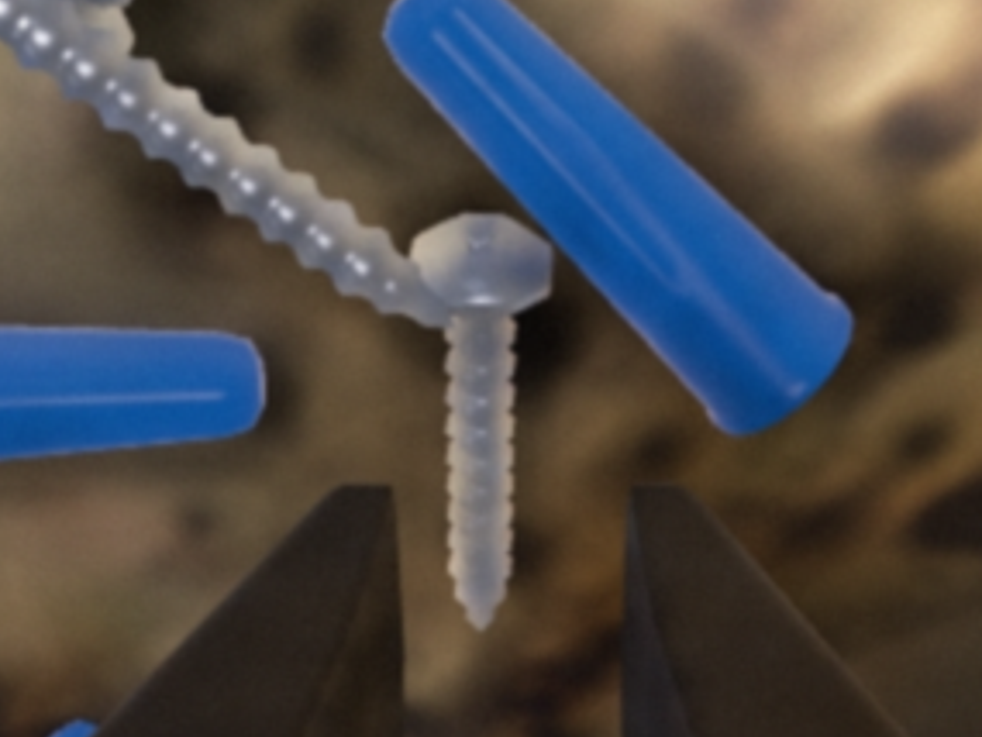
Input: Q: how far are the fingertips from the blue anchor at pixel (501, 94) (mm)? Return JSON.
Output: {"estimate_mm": 25}
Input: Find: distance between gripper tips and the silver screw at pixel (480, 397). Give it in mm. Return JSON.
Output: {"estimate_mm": 11}
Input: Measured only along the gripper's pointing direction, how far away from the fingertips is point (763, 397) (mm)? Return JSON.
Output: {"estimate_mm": 5}
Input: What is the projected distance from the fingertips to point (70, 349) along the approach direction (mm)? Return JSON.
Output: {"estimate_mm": 10}
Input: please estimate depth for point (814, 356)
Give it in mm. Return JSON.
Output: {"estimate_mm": 86}
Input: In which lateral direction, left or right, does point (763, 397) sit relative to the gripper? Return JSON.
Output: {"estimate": "right"}
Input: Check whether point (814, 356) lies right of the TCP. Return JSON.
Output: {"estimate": true}
